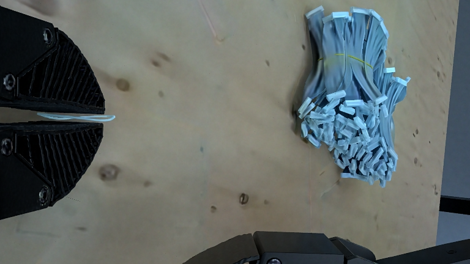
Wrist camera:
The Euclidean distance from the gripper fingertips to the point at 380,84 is 31 cm.
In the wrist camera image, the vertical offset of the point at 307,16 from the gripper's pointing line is 9 cm up.
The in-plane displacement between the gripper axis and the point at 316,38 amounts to 11 cm right and 7 cm up.
